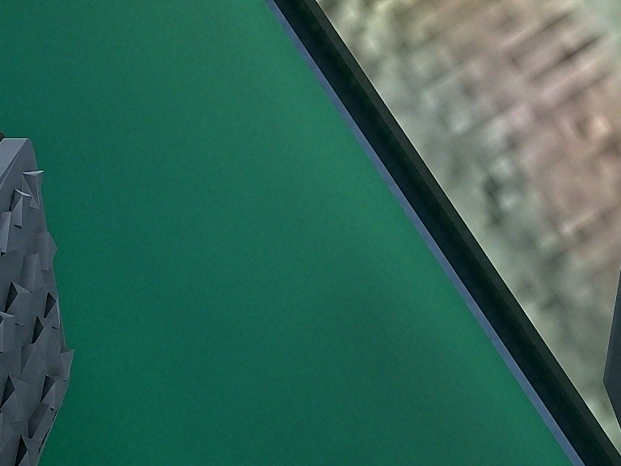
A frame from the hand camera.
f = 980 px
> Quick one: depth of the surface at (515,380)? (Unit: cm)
Approximately 16.6 centimeters.
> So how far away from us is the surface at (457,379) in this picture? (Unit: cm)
Approximately 16.7 centimeters.
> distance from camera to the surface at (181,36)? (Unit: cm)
Approximately 16.8 centimeters.
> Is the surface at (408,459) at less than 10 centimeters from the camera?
No.
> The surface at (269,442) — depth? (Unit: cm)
Approximately 16.8 centimeters.
